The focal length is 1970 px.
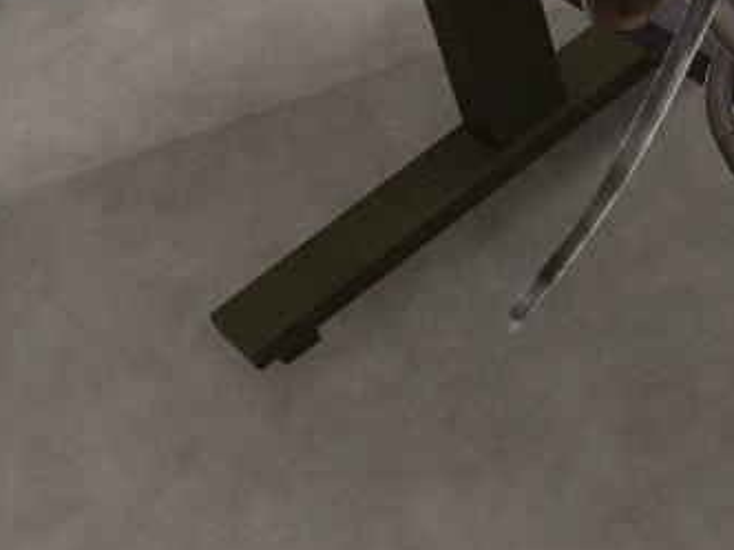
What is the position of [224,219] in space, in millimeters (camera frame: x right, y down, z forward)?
(-137, -53, 1883)

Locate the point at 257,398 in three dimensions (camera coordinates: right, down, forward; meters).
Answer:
(-0.096, 0.109, 1.722)

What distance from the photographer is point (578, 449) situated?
159.4 cm

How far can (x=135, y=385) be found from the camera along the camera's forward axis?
69.77 inches

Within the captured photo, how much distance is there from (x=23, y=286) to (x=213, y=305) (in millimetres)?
212

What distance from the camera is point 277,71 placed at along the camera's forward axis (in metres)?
2.004

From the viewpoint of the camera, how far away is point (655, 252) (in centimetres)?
170.9

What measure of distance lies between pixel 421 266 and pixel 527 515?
0.299 m

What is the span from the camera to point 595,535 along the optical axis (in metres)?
1.535

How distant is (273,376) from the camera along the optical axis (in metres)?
1.734

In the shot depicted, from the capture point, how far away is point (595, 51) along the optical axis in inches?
69.75

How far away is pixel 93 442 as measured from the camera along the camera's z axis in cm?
174.0

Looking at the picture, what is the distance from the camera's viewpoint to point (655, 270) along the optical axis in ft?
5.565

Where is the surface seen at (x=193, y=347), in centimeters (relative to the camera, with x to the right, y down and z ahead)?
(-15.8, 6.6, 178.4)

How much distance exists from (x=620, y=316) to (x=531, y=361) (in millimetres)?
83
